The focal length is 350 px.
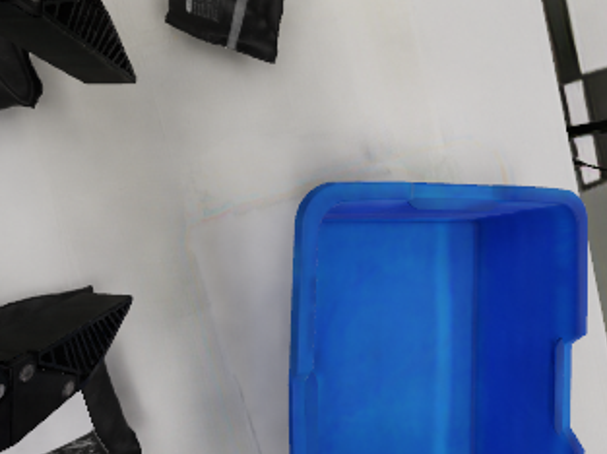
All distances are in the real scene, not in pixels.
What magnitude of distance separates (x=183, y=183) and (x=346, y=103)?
154 millimetres

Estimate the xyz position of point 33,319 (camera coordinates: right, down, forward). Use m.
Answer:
(-0.105, 0.035, 0.127)

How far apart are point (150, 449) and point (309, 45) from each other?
0.343 meters

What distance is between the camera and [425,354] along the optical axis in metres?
0.347

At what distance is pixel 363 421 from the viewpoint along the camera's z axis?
32.9cm

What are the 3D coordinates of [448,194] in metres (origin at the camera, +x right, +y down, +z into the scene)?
(0.100, -0.024, 0.258)

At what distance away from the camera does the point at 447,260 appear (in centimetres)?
34.8

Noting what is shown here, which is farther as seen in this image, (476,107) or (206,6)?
(476,107)

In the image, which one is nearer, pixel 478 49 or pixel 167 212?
pixel 167 212

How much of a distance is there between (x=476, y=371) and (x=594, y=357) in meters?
0.169

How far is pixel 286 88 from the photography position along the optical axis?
10.99 inches

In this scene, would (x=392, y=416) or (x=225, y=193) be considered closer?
(x=225, y=193)

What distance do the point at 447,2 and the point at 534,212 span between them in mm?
207

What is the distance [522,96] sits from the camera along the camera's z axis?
14.58 inches

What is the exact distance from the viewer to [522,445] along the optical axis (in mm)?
339

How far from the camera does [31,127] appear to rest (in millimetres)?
216

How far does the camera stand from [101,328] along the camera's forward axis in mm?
138

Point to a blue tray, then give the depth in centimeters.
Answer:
(456, 356), 36.1 centimeters
